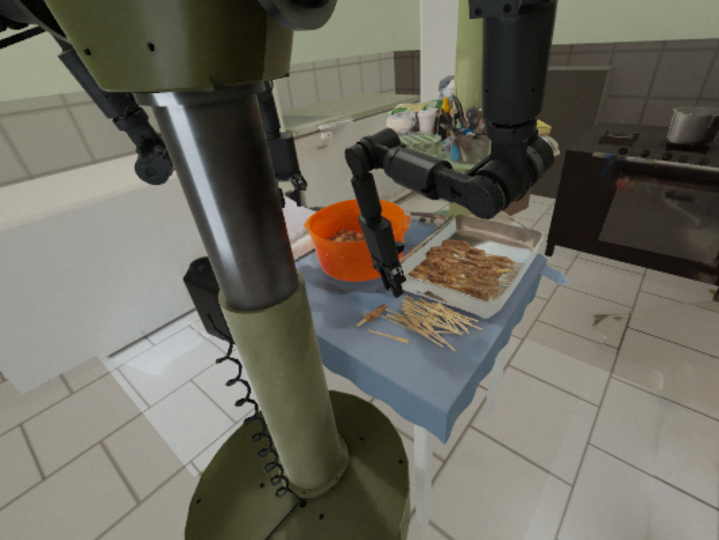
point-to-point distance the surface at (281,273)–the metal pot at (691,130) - 89 inches
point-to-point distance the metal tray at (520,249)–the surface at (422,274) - 14 inches
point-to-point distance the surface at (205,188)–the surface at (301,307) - 10 inches
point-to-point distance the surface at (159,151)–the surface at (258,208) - 16 inches
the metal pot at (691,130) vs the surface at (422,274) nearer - The surface at (422,274)
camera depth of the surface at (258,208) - 22 inches
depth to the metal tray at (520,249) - 45 inches
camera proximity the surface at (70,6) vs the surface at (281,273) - The surface at (70,6)
